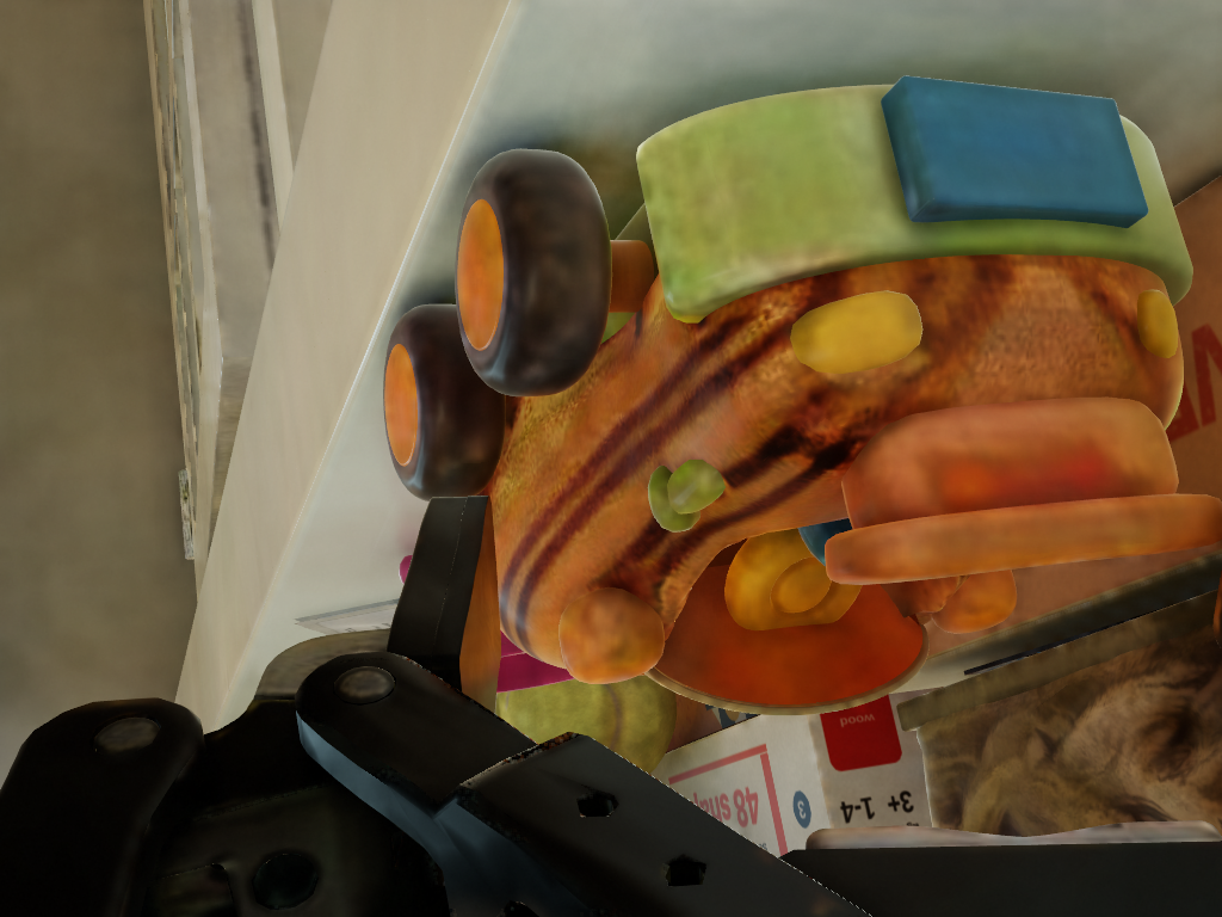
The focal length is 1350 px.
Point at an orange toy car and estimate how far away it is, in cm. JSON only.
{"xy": [761, 542], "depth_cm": 18.9}
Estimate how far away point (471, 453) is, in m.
0.192
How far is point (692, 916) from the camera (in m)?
0.081
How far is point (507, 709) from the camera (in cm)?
43.9
